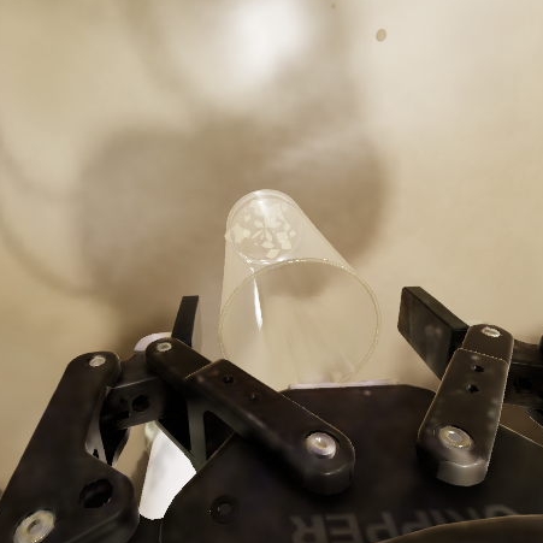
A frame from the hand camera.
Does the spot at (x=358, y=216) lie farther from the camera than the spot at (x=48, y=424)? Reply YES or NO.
YES.
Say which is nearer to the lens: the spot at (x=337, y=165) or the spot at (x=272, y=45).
spot at (x=272, y=45)
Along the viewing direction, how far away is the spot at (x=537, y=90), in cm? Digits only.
29.2
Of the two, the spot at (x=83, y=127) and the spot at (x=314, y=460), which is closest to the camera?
spot at (x=314, y=460)
